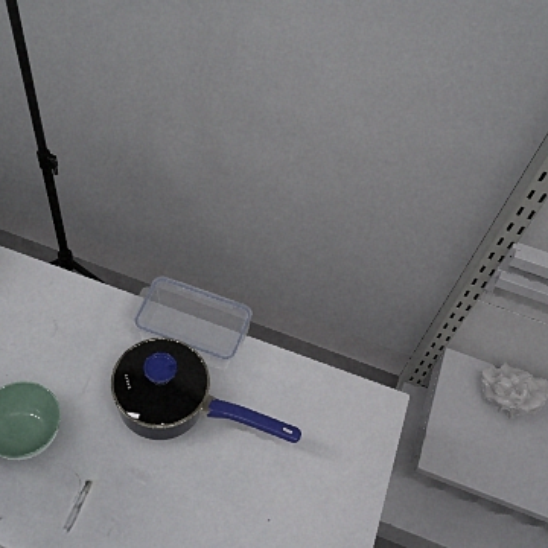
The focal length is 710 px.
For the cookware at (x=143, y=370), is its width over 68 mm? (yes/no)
yes

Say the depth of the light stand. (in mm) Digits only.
1204

